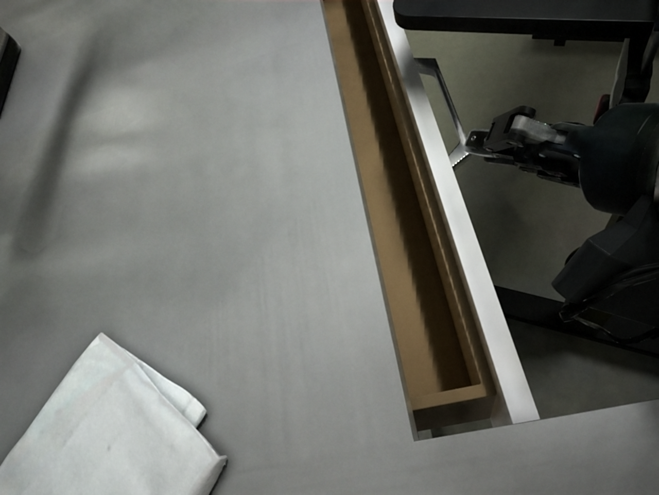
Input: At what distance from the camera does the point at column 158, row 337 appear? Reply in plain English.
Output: Close to 35.9 cm.
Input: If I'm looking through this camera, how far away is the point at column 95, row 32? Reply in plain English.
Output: That's 60.5 cm.
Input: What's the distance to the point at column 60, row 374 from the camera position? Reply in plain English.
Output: It's roughly 36.9 cm from the lens.
